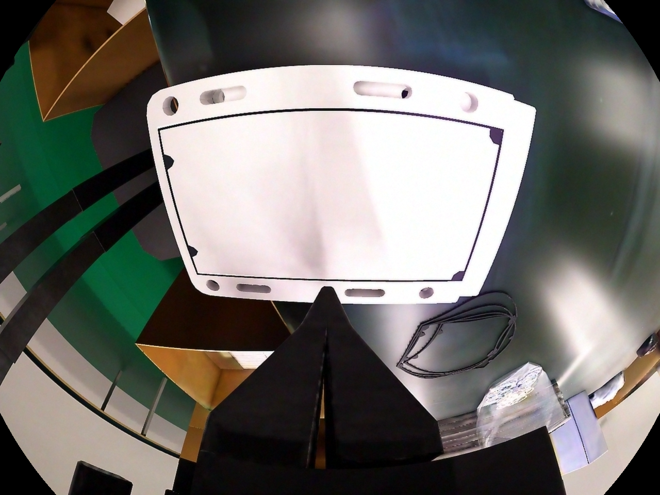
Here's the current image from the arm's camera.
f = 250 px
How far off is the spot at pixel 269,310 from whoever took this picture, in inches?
Approximately 22.5 in
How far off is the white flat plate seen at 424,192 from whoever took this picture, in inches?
Approximately 3.6 in
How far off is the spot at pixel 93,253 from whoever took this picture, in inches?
Approximately 13.0 in
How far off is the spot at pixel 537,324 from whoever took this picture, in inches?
Approximately 8.3 in
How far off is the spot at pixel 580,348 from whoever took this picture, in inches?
Approximately 10.4 in
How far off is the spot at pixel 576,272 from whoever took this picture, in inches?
Approximately 6.7 in
